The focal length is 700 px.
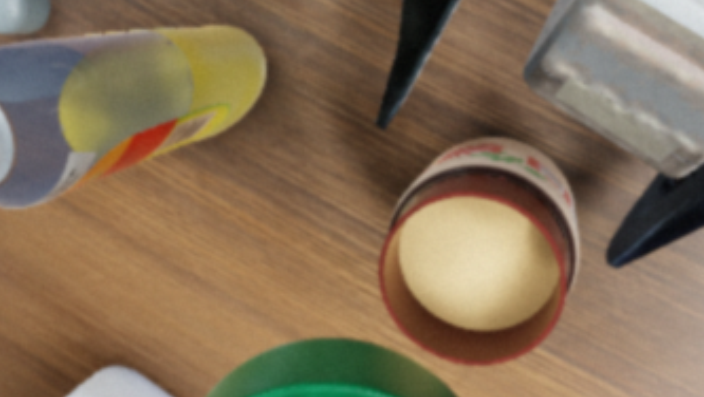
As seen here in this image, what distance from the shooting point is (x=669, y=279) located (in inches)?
11.16

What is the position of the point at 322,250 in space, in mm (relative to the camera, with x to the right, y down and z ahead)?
(-14, 24, 325)

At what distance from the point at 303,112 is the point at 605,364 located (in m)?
0.171

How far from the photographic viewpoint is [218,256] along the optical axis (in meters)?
0.342

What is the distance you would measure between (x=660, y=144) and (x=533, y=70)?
0.093ft

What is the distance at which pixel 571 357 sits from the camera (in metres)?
0.304

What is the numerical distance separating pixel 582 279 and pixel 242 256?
0.157m

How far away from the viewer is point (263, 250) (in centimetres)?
33.4

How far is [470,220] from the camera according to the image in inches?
9.39

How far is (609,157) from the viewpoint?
0.278 m

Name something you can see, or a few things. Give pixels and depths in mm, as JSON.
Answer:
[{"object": "jar", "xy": [499, 254], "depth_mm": 238}, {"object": "container", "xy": [115, 115], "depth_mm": 203}]

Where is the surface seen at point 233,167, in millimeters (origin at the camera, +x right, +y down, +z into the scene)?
(-55, -14, 326)

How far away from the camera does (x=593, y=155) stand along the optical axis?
0.916 feet

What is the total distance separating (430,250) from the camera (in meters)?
0.246

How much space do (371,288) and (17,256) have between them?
19.9cm
